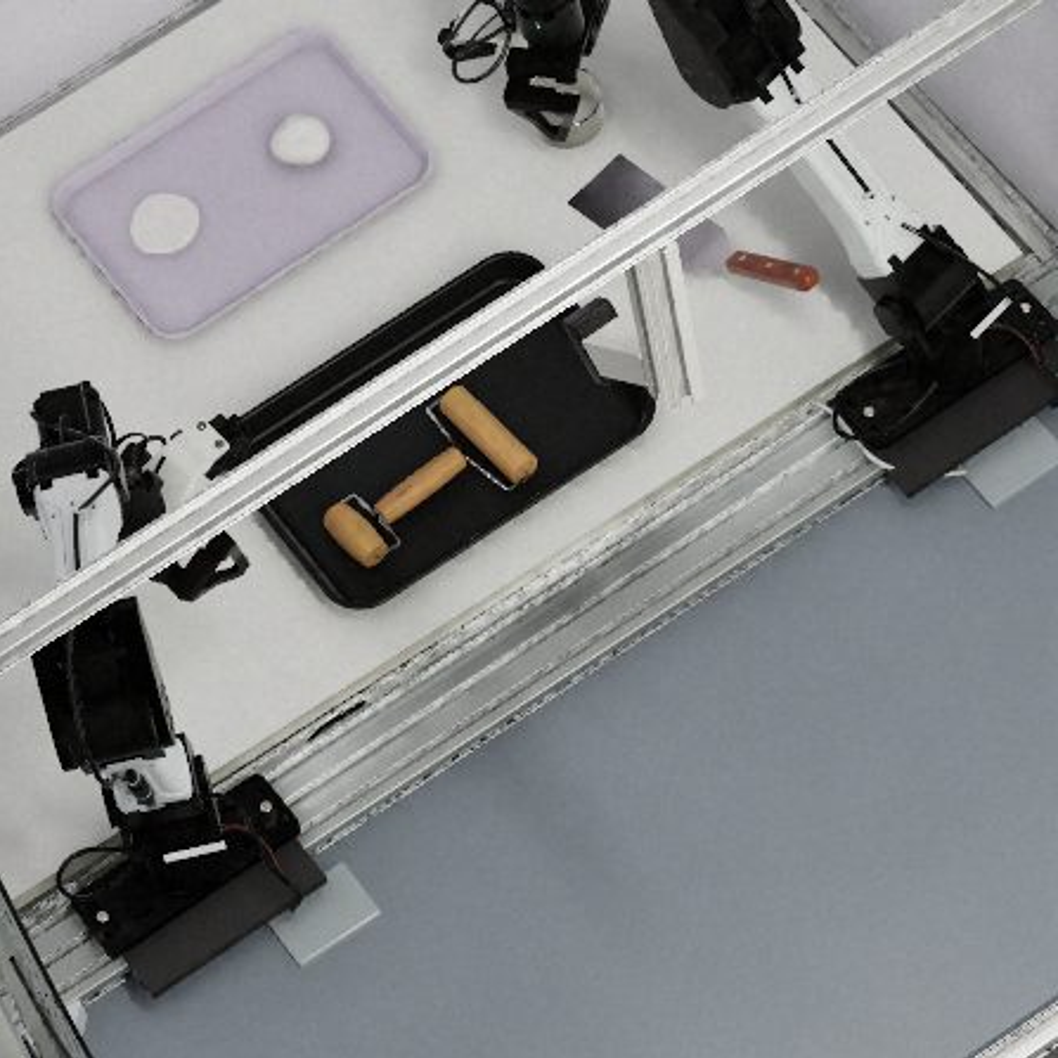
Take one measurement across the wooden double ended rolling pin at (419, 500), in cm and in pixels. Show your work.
Actual size ≈ 17.9 cm
Opposite edges: (359, 560), (499, 421)
Size in pixels = √((499 − 359)² + (560 − 421)²) = 197 px
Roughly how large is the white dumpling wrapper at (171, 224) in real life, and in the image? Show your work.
Actual size ≈ 6.4 cm
Opposite edges: (130, 224), (198, 224)
Size in pixels = 198 − 130 = 68 px
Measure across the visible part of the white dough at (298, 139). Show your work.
Actual size ≈ 5.3 cm
Opposite edges: (272, 135), (328, 144)
Size in pixels = √((328 − 272)² + (144 − 135)²) = 57 px
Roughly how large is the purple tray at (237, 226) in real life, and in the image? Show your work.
Actual size ≈ 31.2 cm
Opposite edges: (101, 273), (380, 91)
Size in pixels = √((380 − 101)² + (273 − 91)²) = 333 px
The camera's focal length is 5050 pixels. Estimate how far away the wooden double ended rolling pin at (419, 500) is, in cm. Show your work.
Distance from the camera = focal length × actual size ÷ size in pixels = 5050 × 17.9 ÷ 197 = 458.9 cm
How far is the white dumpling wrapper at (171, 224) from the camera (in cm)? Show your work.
Distance from the camera = focal length × actual size ÷ size in pixels = 5050 × 6.4 ÷ 68 = 475.3 cm
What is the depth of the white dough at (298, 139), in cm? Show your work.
Distance from the camera = focal length × actual size ÷ size in pixels = 5050 × 5.3 ÷ 57 = 469.6 cm
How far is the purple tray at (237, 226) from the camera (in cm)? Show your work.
Distance from the camera = focal length × actual size ÷ size in pixels = 5050 × 31.2 ÷ 333 = 473.2 cm
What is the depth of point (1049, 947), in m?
4.173
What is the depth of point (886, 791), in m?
4.268
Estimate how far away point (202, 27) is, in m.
4.754
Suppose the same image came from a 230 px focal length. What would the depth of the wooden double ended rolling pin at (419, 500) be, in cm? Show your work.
Distance from the camera = focal length × actual size ÷ size in pixels = 230 × 17.9 ÷ 197 = 20.9 cm
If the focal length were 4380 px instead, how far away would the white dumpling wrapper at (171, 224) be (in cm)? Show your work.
Distance from the camera = focal length × actual size ÷ size in pixels = 4380 × 6.4 ÷ 68 = 412.2 cm
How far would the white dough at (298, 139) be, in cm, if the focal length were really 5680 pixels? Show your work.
Distance from the camera = focal length × actual size ÷ size in pixels = 5680 × 5.3 ÷ 57 = 528.1 cm
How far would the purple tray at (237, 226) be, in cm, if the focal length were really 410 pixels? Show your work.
Distance from the camera = focal length × actual size ÷ size in pixels = 410 × 31.2 ÷ 333 = 38.4 cm
